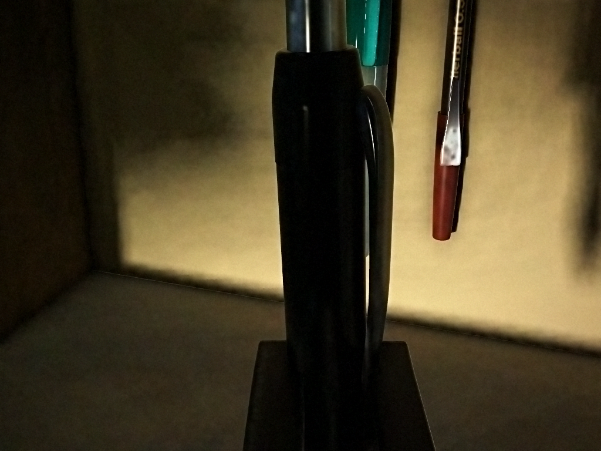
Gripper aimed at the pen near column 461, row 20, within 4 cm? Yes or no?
No
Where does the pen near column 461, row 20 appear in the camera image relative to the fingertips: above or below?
Above
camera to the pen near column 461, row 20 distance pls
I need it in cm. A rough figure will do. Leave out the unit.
26
